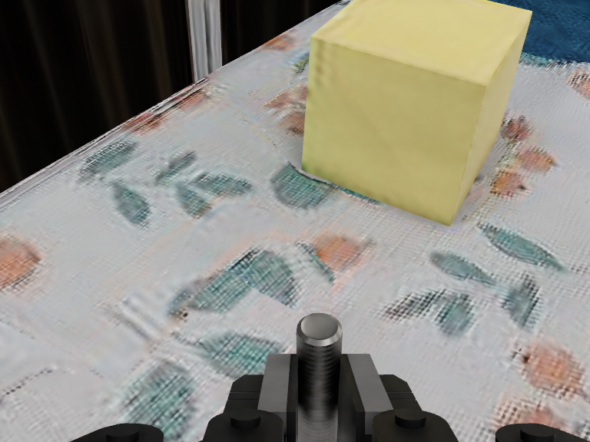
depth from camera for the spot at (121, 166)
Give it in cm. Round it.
29
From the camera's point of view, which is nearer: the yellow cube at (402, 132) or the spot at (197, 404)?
spot at (197, 404)
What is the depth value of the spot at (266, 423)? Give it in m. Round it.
0.10
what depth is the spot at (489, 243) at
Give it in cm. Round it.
27
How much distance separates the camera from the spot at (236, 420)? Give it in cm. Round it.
10
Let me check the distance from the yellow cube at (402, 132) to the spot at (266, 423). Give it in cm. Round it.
17
